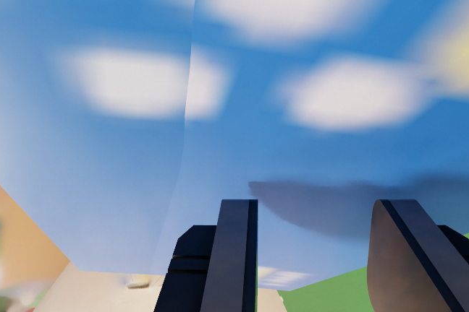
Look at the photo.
<question>In the gripper's frame, what is the left/right and up/down move toward the spot at pixel (x=346, y=190), in mm? Use signs: + is left and down.</question>
<answer>[-7, -9]</answer>
<question>gap between jaw tips and the spot at pixel (x=41, y=216), in mm?</question>
<answer>78</answer>
<question>I want to know how far the spot at pixel (x=346, y=190) is from the camera. Use mm.</question>
<answer>96</answer>
<question>What's the lateral misalignment of the spot at pixel (x=320, y=256) relative to the jaws, in mm? Positive means left.</question>
<answer>-10</answer>
